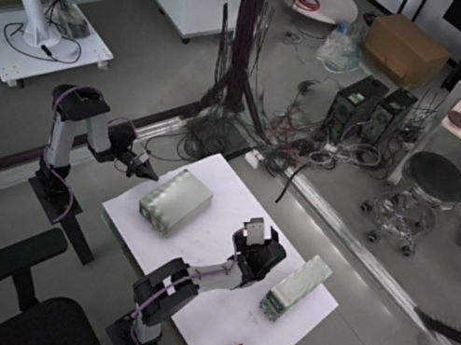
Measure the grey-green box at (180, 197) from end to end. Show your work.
Actual span ≈ 23.5 cm
Edges: (149, 222), (201, 181)
Span in the image = sqrt((201 - 149)^2 + (222 - 181)^2) = 66 px
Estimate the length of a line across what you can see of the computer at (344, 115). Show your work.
Actual span ≈ 53.0 cm
Edges: (328, 137), (374, 77)
Span in the image = sqrt((374 - 328)^2 + (137 - 77)^2) = 76 px
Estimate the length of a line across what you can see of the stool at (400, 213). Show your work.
Actual span ≈ 63.9 cm
Edges: (373, 242), (452, 162)
Span in the image = sqrt((452 - 373)^2 + (242 - 162)^2) = 112 px
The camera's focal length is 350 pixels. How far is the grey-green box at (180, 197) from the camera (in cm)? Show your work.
Depth = focal length * actual span / span in the image = 350 * 23.5 / 66 = 124.6 cm
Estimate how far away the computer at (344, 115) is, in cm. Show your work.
Depth = focal length * actual span / span in the image = 350 * 53.0 / 76 = 244.1 cm
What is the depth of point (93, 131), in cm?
111.1
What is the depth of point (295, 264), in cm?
131.2
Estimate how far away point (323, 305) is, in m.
1.249
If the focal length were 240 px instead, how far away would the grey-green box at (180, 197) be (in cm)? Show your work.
Depth = focal length * actual span / span in the image = 240 * 23.5 / 66 = 85.5 cm
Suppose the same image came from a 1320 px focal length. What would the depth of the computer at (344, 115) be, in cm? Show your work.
Depth = focal length * actual span / span in the image = 1320 * 53.0 / 76 = 920.5 cm
